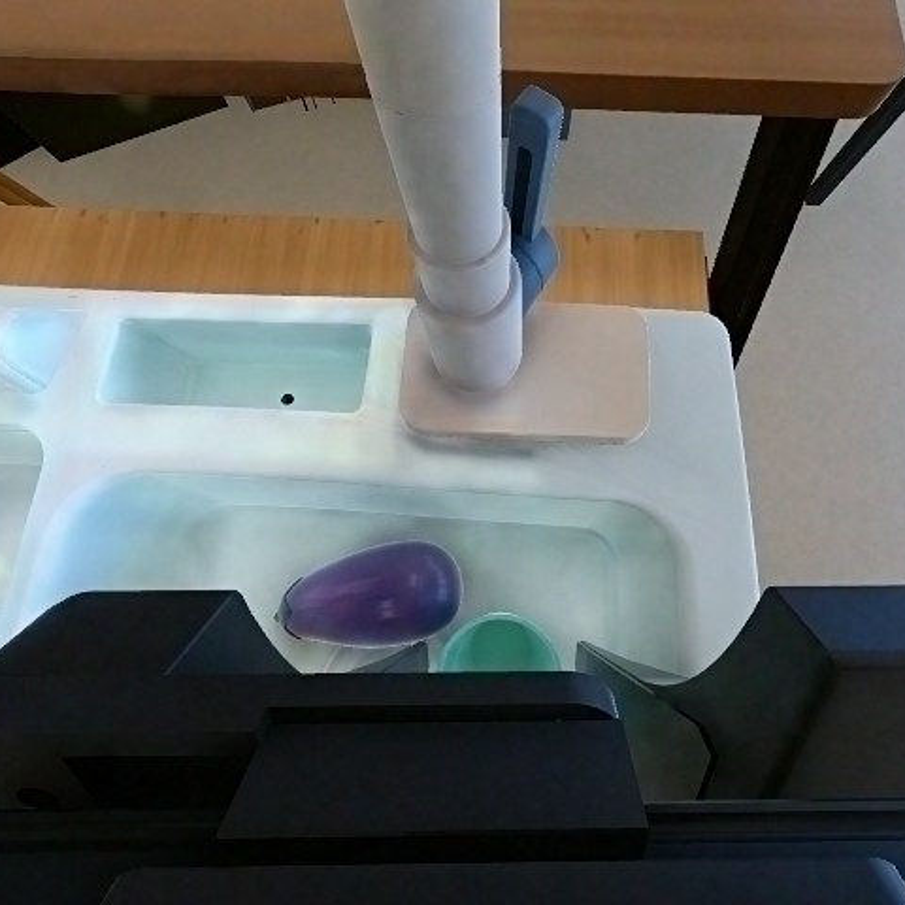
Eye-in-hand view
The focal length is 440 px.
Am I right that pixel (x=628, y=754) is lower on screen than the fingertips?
yes
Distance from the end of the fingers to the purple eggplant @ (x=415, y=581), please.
1.5 in
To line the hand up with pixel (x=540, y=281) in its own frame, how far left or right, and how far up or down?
0.5 in to the right, 4.6 in up
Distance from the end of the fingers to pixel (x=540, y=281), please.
4.8 in
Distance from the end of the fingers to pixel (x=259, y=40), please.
10.1 in
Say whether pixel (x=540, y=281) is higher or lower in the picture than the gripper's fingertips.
higher
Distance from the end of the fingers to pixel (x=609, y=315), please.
4.8 in
